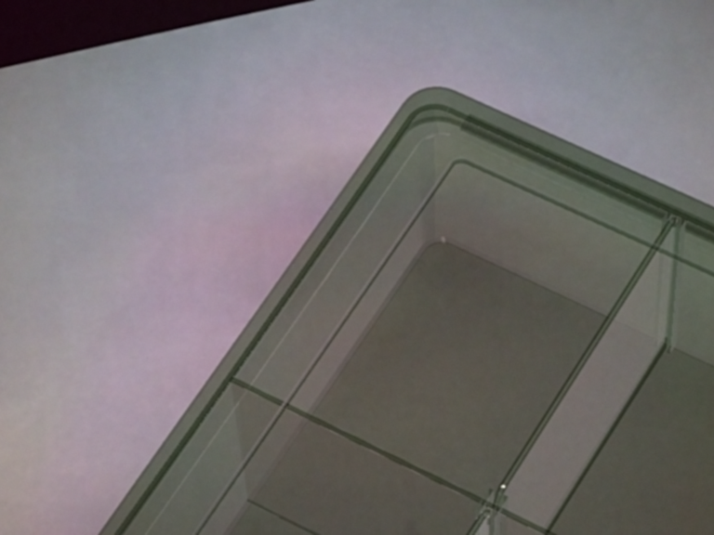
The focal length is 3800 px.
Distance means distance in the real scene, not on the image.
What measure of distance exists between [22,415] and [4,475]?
12mm

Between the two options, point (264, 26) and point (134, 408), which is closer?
point (134, 408)

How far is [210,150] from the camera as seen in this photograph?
686mm

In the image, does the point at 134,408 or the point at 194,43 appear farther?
the point at 194,43

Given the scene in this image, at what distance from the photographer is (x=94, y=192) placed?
68.2cm

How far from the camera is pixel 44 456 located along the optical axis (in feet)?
2.137

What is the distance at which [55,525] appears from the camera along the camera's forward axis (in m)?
0.644

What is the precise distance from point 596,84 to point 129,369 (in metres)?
0.103

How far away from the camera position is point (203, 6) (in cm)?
108.8

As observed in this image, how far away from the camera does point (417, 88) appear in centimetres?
69.3

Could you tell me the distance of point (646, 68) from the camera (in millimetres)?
695

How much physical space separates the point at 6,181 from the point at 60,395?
4.7 centimetres

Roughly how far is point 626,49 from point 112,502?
0.132 meters

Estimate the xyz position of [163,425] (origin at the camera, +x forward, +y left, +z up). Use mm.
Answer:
(654, 33, -27)

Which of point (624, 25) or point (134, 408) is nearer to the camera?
point (134, 408)

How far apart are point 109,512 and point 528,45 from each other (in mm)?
123

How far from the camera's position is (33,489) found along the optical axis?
64.8cm

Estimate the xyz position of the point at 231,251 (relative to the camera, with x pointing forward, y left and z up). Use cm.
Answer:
(67.4, 2.2, 0.3)

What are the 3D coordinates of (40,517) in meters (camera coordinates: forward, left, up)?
(0.644, 0.054, -0.043)

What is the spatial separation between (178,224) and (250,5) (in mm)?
416

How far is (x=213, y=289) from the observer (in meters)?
0.670
